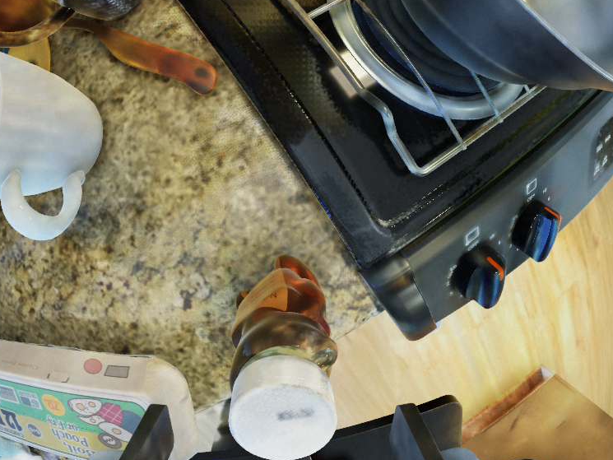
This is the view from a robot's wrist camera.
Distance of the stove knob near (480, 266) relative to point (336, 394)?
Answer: 118.3 centimeters
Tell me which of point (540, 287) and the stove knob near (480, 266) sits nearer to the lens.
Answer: the stove knob near (480, 266)
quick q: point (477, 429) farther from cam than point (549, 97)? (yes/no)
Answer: yes
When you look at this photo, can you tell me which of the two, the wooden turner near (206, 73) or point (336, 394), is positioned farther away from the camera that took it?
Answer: point (336, 394)
